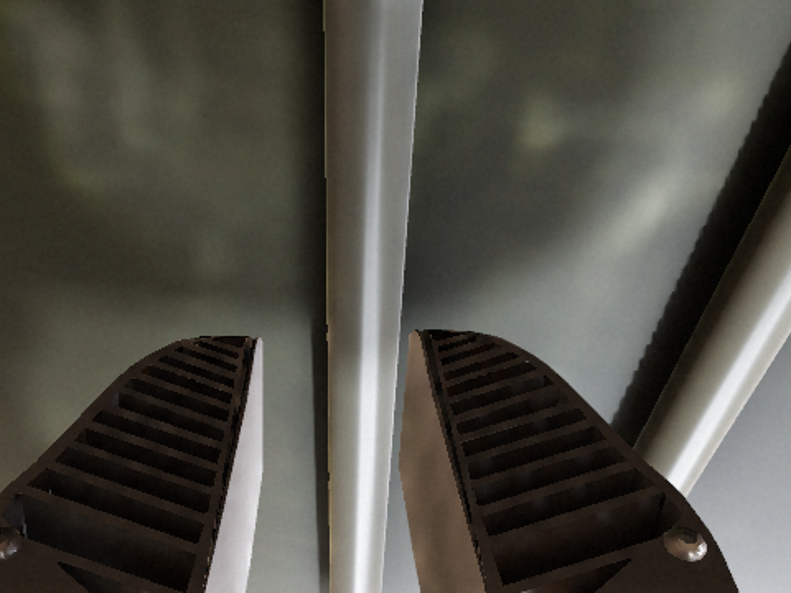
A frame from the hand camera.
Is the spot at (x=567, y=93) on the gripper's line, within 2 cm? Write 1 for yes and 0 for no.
0
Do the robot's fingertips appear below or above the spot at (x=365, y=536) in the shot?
above
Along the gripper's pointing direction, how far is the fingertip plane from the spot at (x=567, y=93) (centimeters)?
3.6 cm
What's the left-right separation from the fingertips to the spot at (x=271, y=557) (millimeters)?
left 15 mm
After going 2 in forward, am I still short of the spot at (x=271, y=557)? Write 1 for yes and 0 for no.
1
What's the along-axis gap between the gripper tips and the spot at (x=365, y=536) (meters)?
0.058 m
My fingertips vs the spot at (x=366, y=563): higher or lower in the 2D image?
higher
